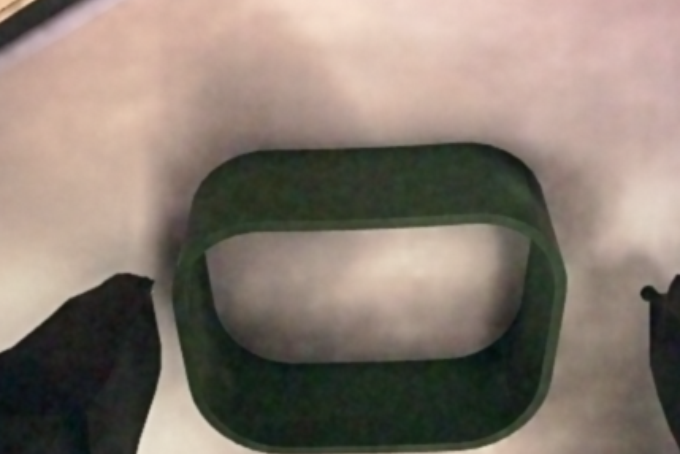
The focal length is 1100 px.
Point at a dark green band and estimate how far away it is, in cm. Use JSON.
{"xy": [378, 407], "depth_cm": 15.0}
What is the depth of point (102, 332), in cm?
12.5
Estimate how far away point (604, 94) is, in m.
0.14
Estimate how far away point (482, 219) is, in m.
0.12
